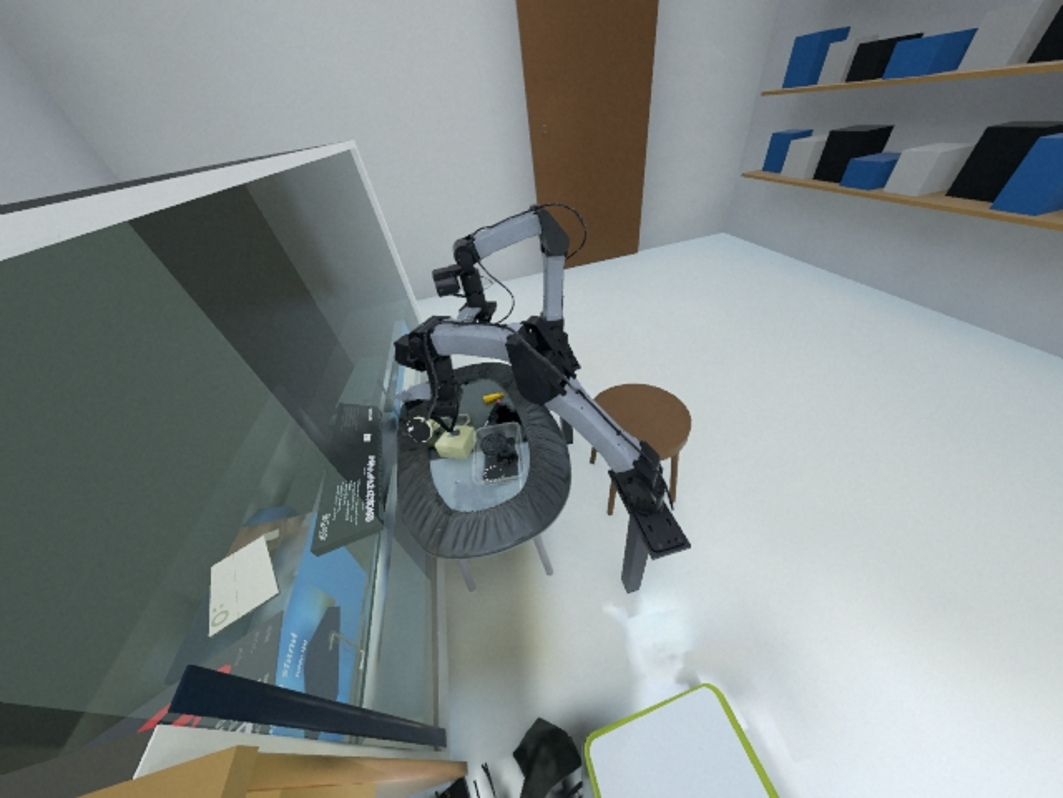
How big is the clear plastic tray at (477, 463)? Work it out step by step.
Real size ≈ 13.5 cm
Edge pixels: (473, 453), (524, 453)
Size in the image = 524 - 473 = 51 px
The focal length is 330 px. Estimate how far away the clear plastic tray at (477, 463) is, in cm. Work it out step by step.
Distance = focal length * real size / size in the image = 330 * 13.5 / 51 = 87.4 cm
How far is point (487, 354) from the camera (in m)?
0.586
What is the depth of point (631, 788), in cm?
57.8
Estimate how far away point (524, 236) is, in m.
0.872
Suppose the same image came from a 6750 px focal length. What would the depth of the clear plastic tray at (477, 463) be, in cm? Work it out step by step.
Distance = focal length * real size / size in the image = 6750 * 13.5 / 51 = 1786.8 cm
